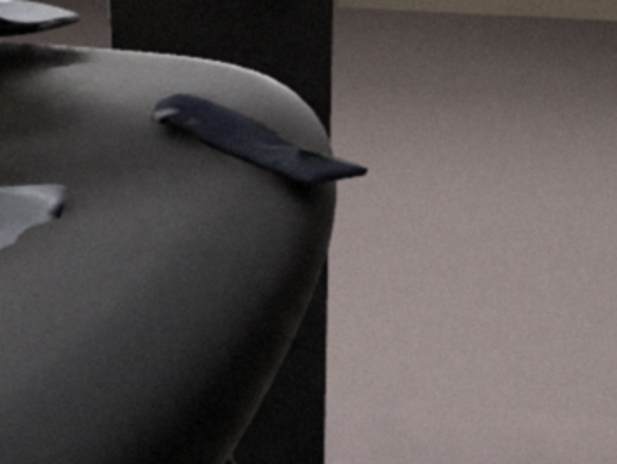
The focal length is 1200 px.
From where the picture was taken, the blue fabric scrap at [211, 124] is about 356 millimetres away.
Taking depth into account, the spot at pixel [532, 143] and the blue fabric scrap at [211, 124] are 1952 millimetres apart.
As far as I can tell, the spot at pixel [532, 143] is 2250 millimetres from the camera.
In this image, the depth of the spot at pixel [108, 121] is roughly 380 millimetres.
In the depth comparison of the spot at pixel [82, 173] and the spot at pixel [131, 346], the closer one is the spot at pixel [131, 346].
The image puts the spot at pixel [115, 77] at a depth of 435 millimetres.
